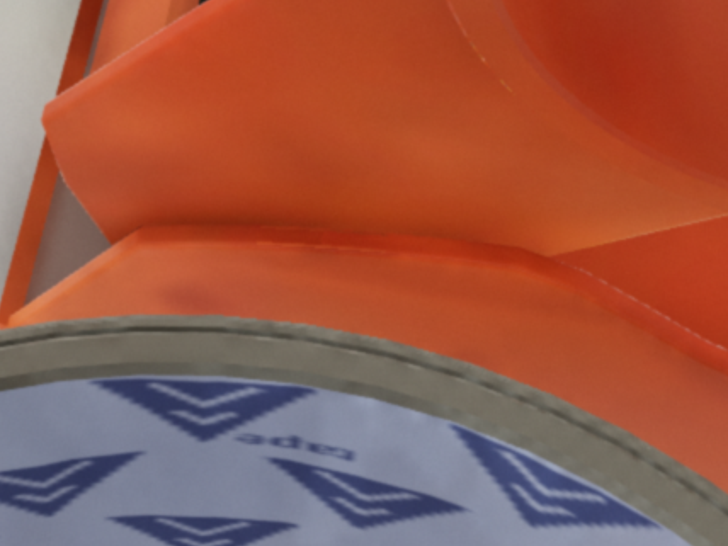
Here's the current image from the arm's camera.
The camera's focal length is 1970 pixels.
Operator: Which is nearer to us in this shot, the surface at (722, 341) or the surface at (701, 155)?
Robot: the surface at (701, 155)
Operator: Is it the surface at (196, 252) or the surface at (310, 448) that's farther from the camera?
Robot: the surface at (196, 252)
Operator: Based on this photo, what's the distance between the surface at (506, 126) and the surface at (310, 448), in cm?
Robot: 6.1 cm
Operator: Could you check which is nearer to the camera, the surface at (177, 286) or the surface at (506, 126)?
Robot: the surface at (506, 126)
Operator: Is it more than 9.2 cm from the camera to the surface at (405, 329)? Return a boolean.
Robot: true
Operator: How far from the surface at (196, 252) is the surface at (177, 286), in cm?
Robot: 0.8 cm
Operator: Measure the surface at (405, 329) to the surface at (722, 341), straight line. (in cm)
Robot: 5.0 cm
